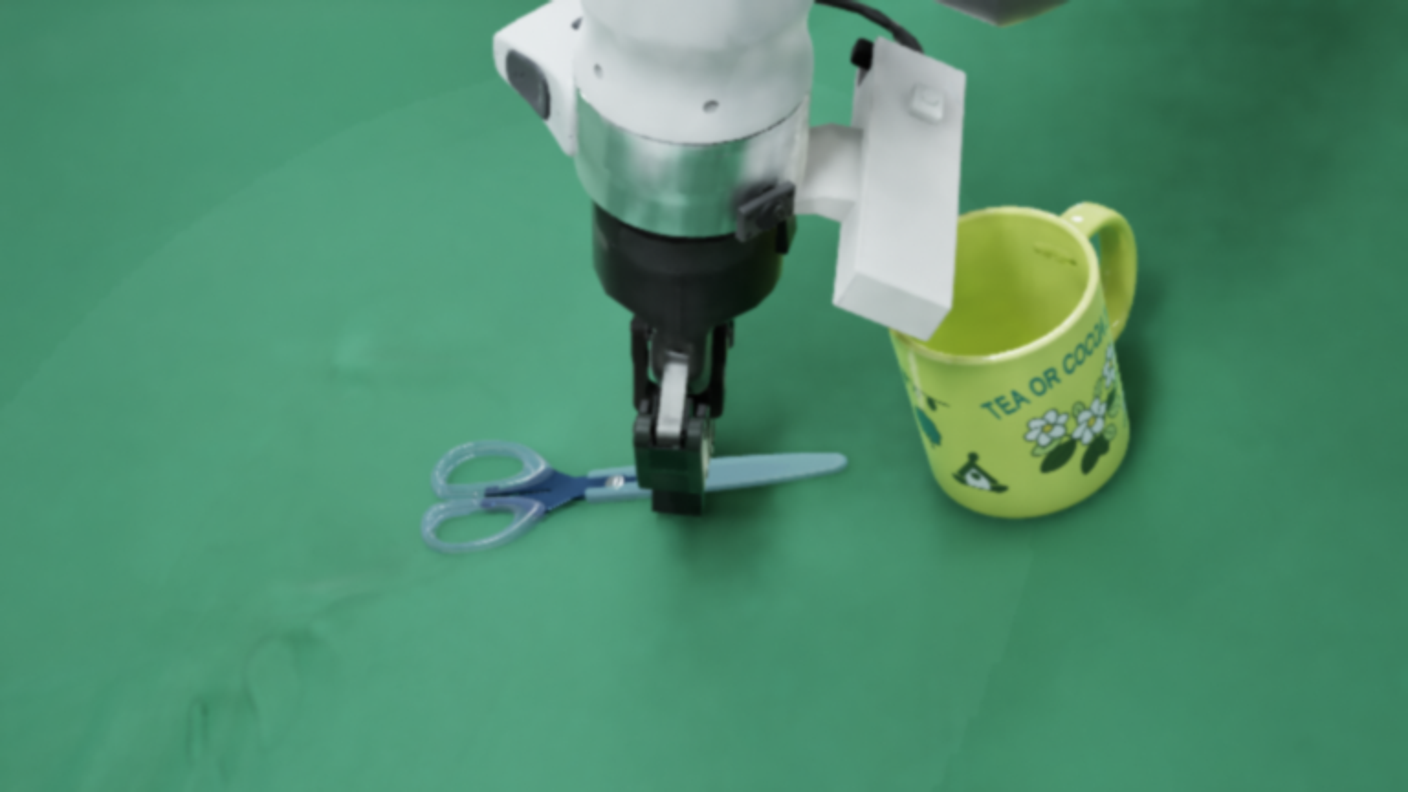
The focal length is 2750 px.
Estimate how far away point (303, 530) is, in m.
1.214
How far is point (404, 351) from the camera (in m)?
1.278
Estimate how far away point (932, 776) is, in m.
1.036
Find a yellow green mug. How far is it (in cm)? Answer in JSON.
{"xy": [1029, 398], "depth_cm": 106.0}
